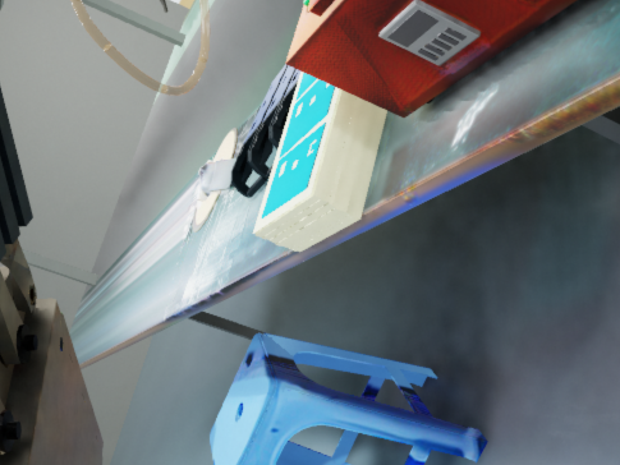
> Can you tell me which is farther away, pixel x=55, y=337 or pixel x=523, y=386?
pixel x=523, y=386
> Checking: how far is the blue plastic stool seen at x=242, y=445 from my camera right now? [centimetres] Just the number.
166.3
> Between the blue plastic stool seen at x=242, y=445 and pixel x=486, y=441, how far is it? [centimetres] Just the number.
50.2
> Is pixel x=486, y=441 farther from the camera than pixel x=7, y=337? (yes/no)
Yes
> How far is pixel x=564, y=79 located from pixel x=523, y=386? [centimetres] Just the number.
125.4
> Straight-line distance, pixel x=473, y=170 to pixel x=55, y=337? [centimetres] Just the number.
40.6
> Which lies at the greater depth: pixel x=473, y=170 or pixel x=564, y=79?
pixel x=473, y=170
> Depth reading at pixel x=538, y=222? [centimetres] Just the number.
181.5
